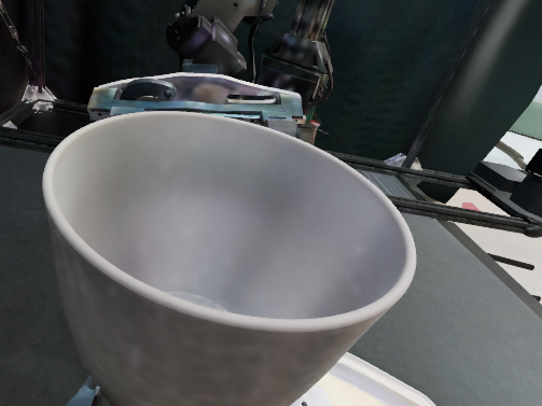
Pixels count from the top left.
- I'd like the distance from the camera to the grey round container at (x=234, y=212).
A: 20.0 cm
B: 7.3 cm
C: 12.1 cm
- A
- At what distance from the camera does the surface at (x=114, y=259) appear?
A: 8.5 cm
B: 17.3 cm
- B
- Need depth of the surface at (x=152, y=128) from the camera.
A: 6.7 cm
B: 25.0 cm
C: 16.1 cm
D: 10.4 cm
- C
